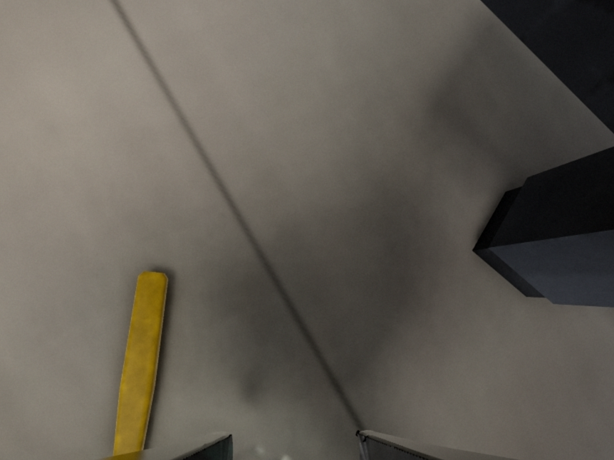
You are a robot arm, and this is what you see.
The alignment correction needed for the yellow handled wire brush in the end effector's frame is 5 centimeters left and 2 centimeters up.
Relative to the jaws, the side-to-side position of the spot at pixel (554, 290) is 12 centimeters right.
Depth aside, aligning with the spot at pixel (612, 148) needs a move of 12 centimeters right and 10 centimeters up.
